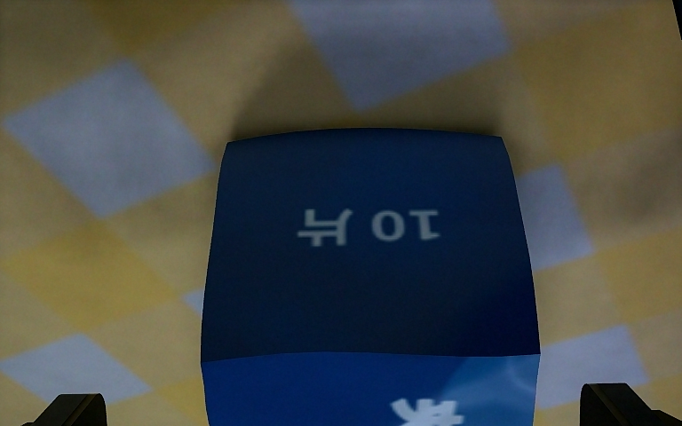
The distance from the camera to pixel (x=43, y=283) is 16.9 cm.
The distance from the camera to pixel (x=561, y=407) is 20.7 cm.
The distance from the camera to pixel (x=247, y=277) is 11.5 cm.
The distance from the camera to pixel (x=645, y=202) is 15.3 cm.
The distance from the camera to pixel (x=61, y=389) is 19.9 cm.
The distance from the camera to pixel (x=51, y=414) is 12.8 cm.
